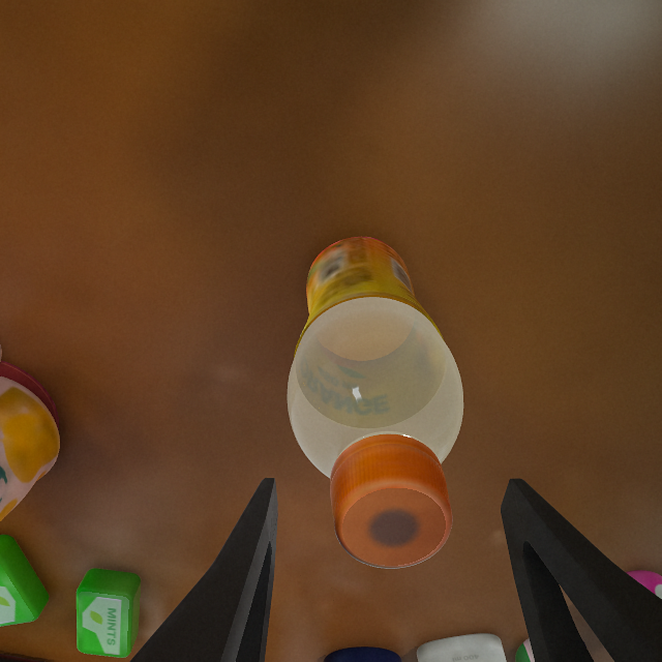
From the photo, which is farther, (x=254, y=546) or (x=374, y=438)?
(x=374, y=438)

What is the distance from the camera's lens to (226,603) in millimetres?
80

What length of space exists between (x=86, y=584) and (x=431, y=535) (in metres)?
0.393

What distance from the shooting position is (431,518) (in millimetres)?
116

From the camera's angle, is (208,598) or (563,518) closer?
(208,598)

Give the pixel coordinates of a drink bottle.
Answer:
(354, 373)

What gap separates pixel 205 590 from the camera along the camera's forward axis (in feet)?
0.273

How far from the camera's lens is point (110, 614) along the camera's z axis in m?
0.399

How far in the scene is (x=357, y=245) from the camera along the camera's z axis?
10.26 inches

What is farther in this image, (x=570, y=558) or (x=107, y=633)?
(x=107, y=633)

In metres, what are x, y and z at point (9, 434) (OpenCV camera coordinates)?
(-0.208, 0.067, 0.298)

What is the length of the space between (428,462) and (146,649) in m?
0.075

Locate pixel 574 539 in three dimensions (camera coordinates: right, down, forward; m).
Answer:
(0.051, 0.044, 0.097)

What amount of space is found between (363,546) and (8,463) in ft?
0.903

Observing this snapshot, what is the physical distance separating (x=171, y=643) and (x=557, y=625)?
0.086m

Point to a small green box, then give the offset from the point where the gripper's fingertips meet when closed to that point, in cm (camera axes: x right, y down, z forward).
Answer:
[95,604], offset (-21.7, 19.0, 26.8)

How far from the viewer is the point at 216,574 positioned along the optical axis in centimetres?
8.7

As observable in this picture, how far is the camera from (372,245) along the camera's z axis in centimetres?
26.3

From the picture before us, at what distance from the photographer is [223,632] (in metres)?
0.075
